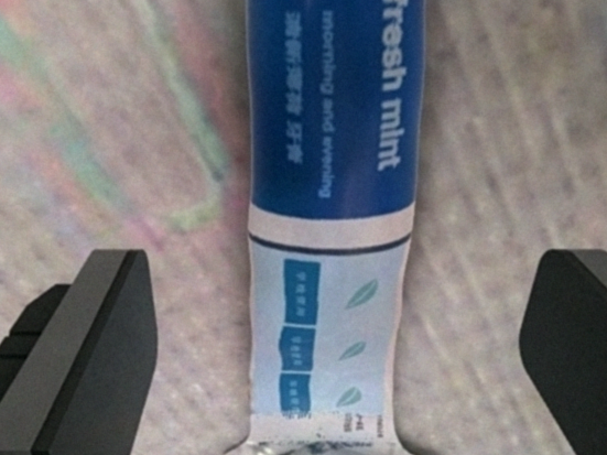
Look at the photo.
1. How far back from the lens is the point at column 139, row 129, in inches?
About 5 inches from the camera.
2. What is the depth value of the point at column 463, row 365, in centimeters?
The camera is 17 centimeters from the point at column 463, row 365.
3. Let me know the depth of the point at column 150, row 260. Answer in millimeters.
The point at column 150, row 260 sits about 152 millimeters away.
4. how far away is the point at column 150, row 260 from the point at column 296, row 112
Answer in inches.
3 inches or so.
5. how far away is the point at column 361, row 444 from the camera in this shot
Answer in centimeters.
18 centimeters.
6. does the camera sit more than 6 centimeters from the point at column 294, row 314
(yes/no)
Yes.
